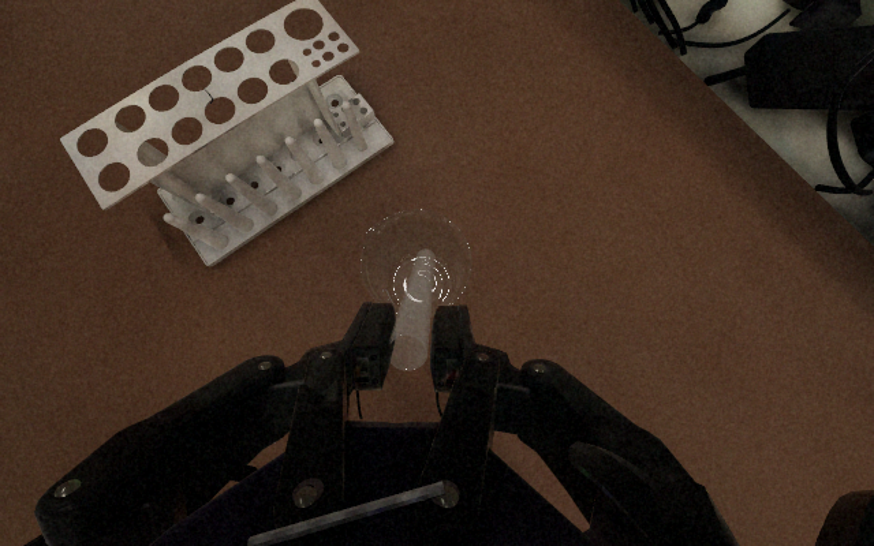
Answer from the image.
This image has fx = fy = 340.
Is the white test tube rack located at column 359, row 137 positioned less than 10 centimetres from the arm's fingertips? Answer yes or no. No
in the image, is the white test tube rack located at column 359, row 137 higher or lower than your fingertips Higher
